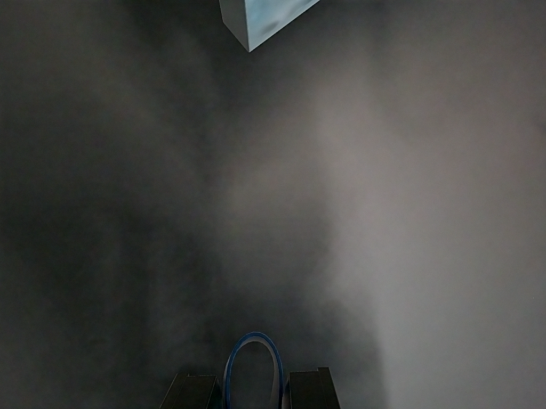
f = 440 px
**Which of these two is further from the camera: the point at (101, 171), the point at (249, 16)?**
point at (101, 171)

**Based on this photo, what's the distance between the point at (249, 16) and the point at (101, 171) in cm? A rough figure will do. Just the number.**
15

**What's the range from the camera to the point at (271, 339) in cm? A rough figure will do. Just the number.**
19

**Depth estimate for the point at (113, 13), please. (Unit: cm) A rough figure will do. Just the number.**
21

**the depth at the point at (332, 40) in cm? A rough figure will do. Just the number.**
21

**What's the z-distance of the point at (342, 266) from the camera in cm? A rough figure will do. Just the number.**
19

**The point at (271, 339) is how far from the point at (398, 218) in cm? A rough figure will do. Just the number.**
8

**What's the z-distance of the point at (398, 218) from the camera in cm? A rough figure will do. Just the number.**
20

